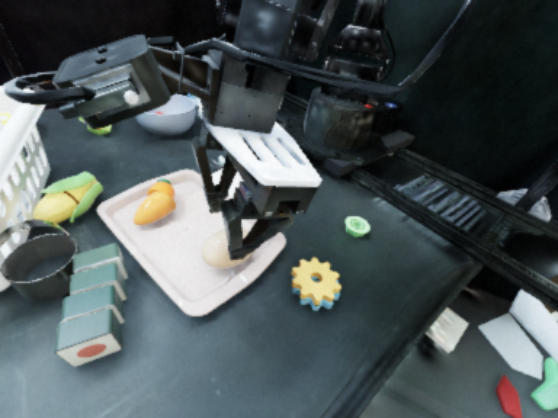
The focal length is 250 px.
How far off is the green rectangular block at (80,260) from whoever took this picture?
It's roughly 224 millimetres from the lens.

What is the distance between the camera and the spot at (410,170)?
Looks like 535 millimetres.

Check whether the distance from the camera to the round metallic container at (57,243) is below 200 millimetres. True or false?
false

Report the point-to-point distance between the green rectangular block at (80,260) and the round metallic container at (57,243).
Around 59 millimetres, point to point.

